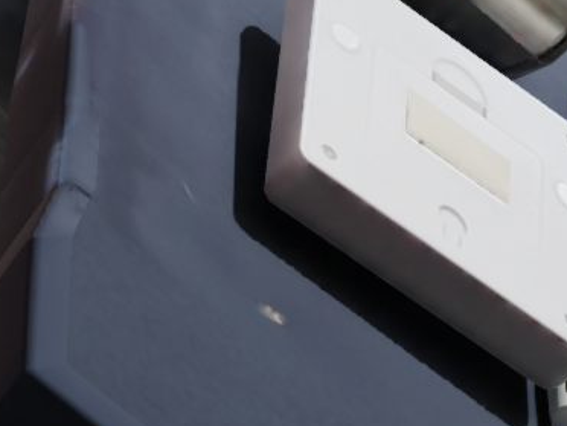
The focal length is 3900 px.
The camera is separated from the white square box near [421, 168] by 86.6cm.
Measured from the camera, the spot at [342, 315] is 84.3cm away.
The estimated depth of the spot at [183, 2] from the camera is 89.3cm.
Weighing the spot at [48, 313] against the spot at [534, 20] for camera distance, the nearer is the spot at [48, 313].
